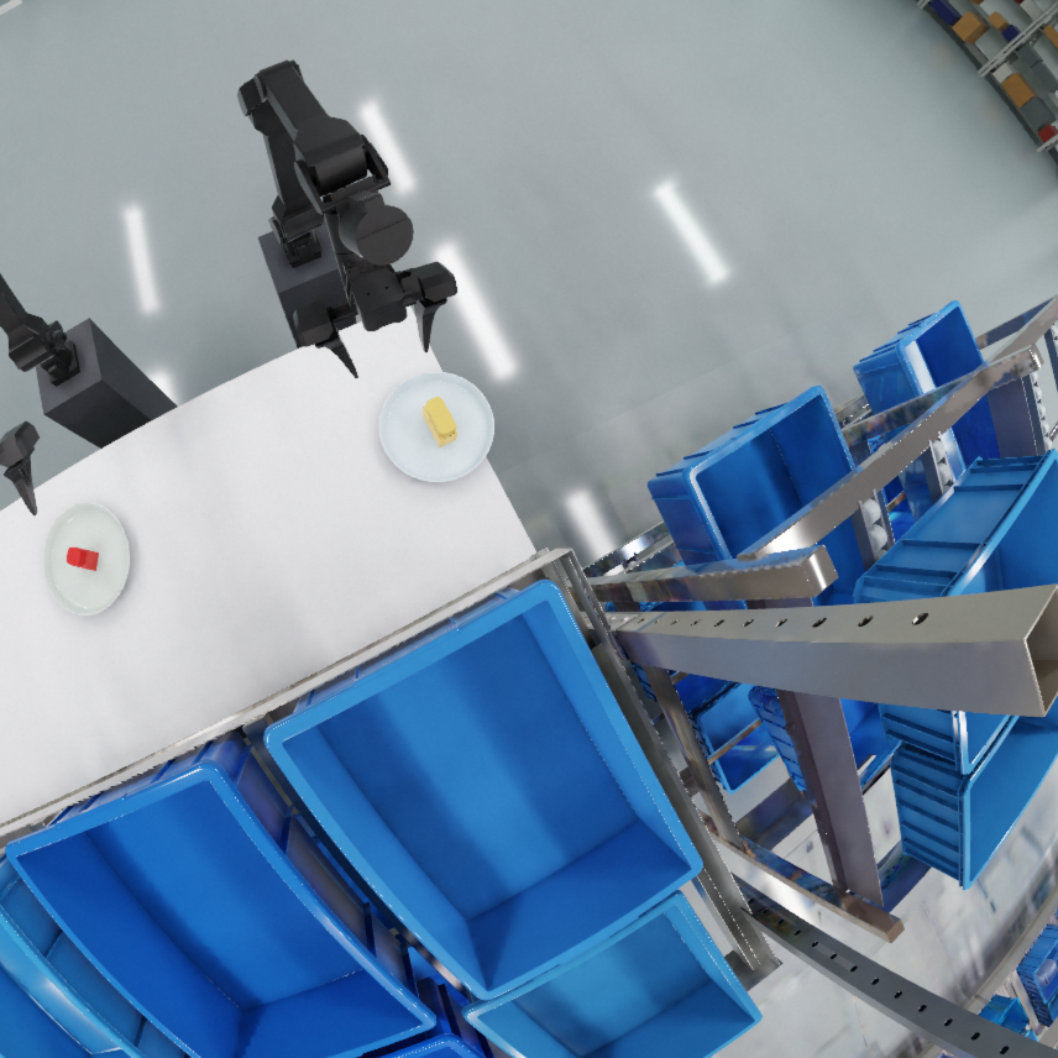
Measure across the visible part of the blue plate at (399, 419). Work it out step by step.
Real span ~ 18.4 cm
Opposite edges: (379, 427), (494, 427)
Span in the image = 494 - 379 = 115 px
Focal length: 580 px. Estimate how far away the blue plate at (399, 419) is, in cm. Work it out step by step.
Depth = focal length * real span / span in the image = 580 * 18.4 / 115 = 92.8 cm
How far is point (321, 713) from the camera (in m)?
0.507
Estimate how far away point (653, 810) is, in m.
0.649
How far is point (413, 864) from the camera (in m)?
0.649
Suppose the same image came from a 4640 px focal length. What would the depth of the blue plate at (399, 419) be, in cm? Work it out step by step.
Depth = focal length * real span / span in the image = 4640 * 18.4 / 115 = 742.4 cm
